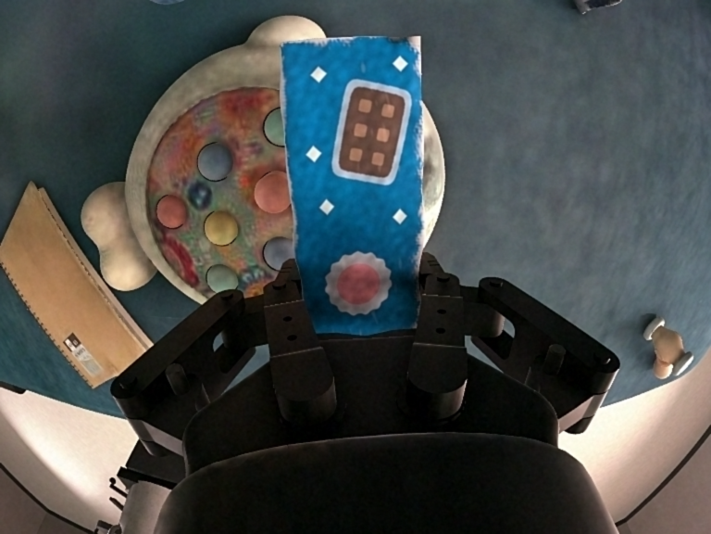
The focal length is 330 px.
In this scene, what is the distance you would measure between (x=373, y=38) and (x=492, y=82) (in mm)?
160

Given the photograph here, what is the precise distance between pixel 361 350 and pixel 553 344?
53 millimetres

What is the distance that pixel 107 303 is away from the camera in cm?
25.7

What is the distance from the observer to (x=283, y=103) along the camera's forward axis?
8.9 cm

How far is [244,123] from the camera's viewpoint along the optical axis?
16.6cm

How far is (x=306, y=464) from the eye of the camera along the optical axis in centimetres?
2.7

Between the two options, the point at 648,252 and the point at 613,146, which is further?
the point at 648,252

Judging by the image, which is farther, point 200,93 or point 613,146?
point 613,146

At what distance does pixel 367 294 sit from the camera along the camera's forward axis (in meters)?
0.118

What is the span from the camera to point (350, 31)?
7.28 inches

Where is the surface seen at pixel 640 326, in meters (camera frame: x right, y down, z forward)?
(0.346, 0.072, 0.296)

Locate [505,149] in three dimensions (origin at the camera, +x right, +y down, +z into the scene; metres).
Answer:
(0.111, -0.087, 0.219)

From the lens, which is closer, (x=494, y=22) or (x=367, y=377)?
(x=367, y=377)

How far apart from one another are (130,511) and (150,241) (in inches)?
20.34

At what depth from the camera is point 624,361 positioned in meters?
0.318

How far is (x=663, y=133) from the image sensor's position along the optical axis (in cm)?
20.2

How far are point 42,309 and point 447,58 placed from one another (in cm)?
47.6
